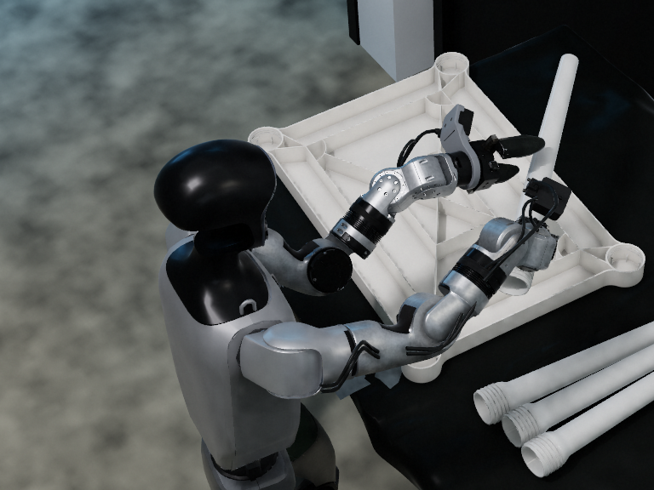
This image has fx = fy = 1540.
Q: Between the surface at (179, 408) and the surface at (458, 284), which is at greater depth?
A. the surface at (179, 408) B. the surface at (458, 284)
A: A
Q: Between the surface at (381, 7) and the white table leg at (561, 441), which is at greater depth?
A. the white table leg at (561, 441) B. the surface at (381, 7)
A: B
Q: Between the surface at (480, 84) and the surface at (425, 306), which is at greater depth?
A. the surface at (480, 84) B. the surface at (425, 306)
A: A
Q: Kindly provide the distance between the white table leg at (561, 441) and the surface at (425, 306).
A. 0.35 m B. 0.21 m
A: A
